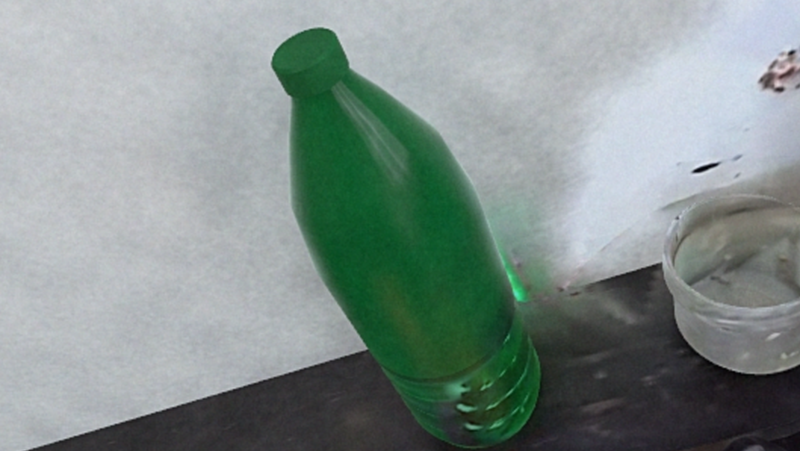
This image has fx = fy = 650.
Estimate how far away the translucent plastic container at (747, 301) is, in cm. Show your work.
Actual size ≈ 10.9 cm
Opposite edges: (748, 194), (748, 373)
Size in pixels = 373 - 194 = 179 px
Distance = focal length · actual size / size in pixels = 650 · 10.9 / 179 = 39.6 cm
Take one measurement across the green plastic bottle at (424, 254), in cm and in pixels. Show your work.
Actual size ≈ 8.7 cm
Opposite edges: (335, 301), (488, 221)
Size in pixels = √((488 - 335)² + (301 - 221)²) = 173 px
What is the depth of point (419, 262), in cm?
29.9
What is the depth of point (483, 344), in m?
0.350
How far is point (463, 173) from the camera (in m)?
0.322
